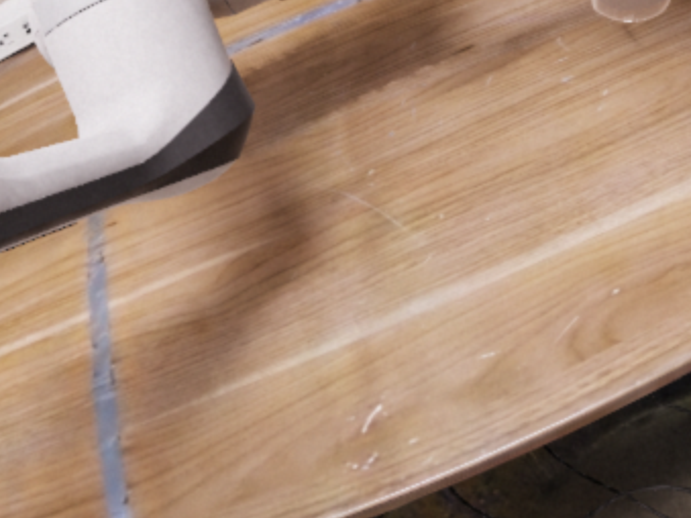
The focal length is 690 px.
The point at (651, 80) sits 50 cm from the camera.
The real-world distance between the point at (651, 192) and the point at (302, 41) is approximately 36 cm.
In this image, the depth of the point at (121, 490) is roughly 45 cm.
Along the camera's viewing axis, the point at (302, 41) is 64 cm out.
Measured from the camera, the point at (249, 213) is 55 cm away.
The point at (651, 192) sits 44 cm from the camera.
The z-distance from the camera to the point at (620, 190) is 45 cm.
